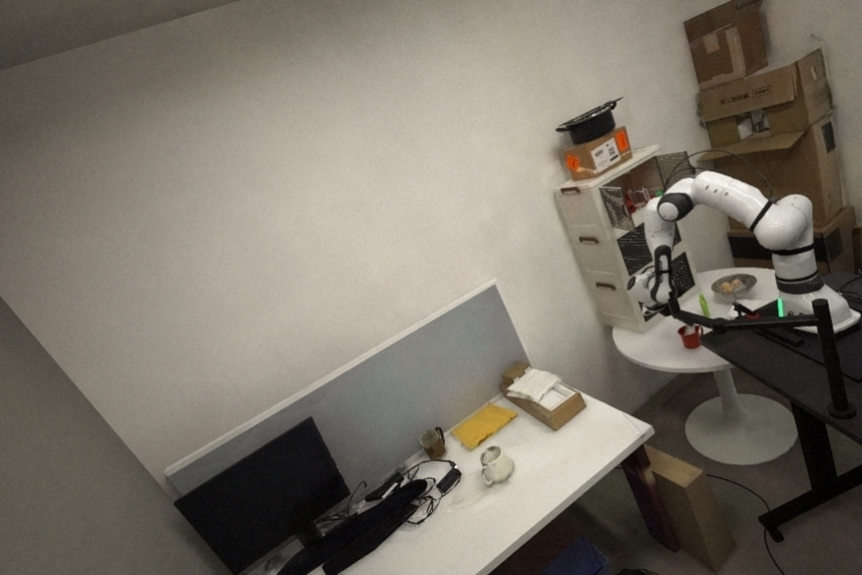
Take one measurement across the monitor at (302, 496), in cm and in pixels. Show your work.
Actual size ≈ 51.9 cm
Endpoints: (267, 443), (339, 551)
Size in the image = sqrt((339 - 267)^2 + (551 - 443)^2) = 130 px
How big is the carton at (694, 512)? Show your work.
Actual size ≈ 50.2 cm
Endpoints: (670, 455), (718, 569)
Size in the image = sqrt((718 - 670)^2 + (569 - 455)^2) = 124 px
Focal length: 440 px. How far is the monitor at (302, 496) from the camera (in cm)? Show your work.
Distance from the camera = focal length * actual size / size in the image = 440 * 51.9 / 130 = 175.7 cm
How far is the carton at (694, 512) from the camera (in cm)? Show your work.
Distance from the camera = focal length * actual size / size in the image = 440 * 50.2 / 124 = 178.1 cm
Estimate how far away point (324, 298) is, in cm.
188.8
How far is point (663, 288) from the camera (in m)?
1.74
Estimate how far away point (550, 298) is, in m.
2.37
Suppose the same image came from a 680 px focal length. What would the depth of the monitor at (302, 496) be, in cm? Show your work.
Distance from the camera = focal length * actual size / size in the image = 680 * 51.9 / 130 = 271.5 cm
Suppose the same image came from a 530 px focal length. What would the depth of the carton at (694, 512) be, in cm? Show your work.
Distance from the camera = focal length * actual size / size in the image = 530 * 50.2 / 124 = 214.6 cm
